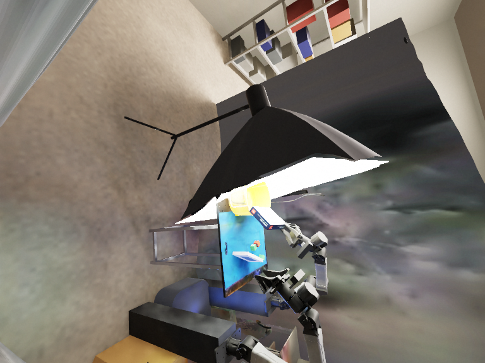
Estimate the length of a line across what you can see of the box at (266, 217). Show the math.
Actual size ≈ 16.9 cm
Endpoints: (255, 206), (278, 229)
Apparent size = √((278 − 255)² + (229 − 206)²) = 33 px
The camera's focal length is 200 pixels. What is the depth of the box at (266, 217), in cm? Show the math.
Distance = focal length × actual size ÷ apparent size = 200 × 16.9 ÷ 33 = 102.4 cm
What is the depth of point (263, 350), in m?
0.88
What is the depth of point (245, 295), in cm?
142.3
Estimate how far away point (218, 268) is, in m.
1.15
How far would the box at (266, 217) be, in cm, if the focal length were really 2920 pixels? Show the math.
Distance = focal length × actual size ÷ apparent size = 2920 × 16.9 ÷ 33 = 1495.4 cm
